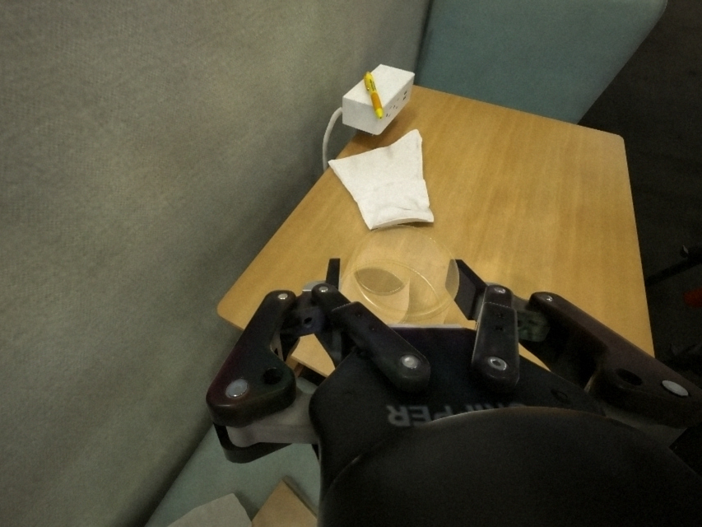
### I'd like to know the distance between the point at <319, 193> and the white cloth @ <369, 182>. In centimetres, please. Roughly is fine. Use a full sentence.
In the real scene, the point at <319, 193> and the white cloth @ <369, 182> are separated by 8 cm, point to point.

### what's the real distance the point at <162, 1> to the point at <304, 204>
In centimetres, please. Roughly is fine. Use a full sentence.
The straight-line distance between the point at <162, 1> and the point at <304, 204> is 24 cm.

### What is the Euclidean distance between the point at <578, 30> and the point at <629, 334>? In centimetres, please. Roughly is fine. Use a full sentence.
The point at <578, 30> and the point at <629, 334> sit about 91 cm from each other.

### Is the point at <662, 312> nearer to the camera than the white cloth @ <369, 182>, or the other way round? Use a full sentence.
Comparing the white cloth @ <369, 182> with the point at <662, 312>, the nearer to the camera is the white cloth @ <369, 182>.

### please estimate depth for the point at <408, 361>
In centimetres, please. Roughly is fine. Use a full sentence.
The distance between the lens and the point at <408, 361> is 7 cm.

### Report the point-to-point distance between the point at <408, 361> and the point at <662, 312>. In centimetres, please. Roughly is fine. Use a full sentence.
The direct distance between the point at <408, 361> and the point at <662, 312> works out to 168 cm.

